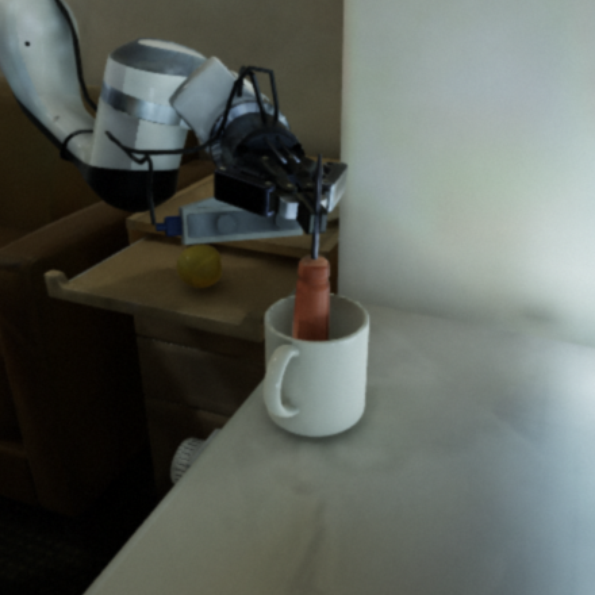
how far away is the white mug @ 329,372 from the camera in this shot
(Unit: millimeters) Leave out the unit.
522
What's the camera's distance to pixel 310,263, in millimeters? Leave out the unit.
514
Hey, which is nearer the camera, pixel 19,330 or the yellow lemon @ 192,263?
yellow lemon @ 192,263
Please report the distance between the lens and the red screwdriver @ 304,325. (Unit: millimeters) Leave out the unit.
534
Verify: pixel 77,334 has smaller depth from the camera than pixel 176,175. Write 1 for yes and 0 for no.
0
